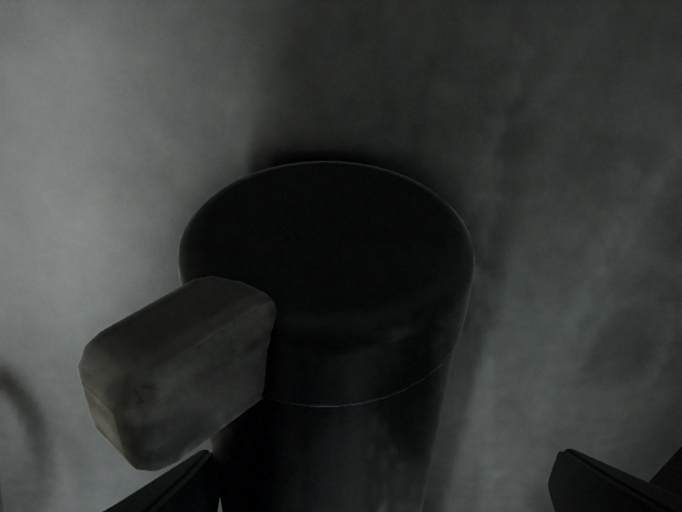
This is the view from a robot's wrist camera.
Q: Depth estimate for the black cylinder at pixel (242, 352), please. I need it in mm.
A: Close to 72mm.
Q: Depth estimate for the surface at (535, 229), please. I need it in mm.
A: Close to 116mm.
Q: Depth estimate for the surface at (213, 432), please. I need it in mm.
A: Close to 77mm.
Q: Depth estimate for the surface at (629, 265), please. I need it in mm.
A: Close to 122mm.
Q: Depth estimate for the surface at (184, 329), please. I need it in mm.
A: Close to 70mm.
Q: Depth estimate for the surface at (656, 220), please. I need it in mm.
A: Close to 116mm.
